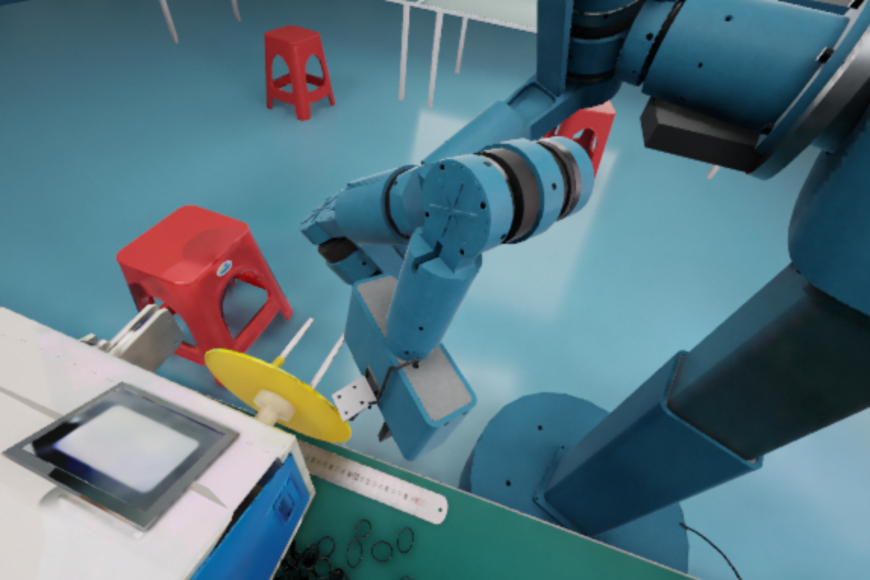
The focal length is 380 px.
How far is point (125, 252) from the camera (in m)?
1.128
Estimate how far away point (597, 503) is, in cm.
82.1
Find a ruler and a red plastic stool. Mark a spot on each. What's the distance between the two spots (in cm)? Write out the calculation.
Ruler: at (312, 458), depth: about 58.3 cm
Red plastic stool: at (193, 235), depth: about 120.4 cm
Difference across the image: about 68.2 cm
Depth difference = 120.4 - 58.3 = 62.1 cm
Straight-line distance = sqrt(difference across the image^2 + depth difference^2) = sqrt(68.2^2 + 62.1^2) = 92.2 cm
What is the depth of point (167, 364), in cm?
141.3
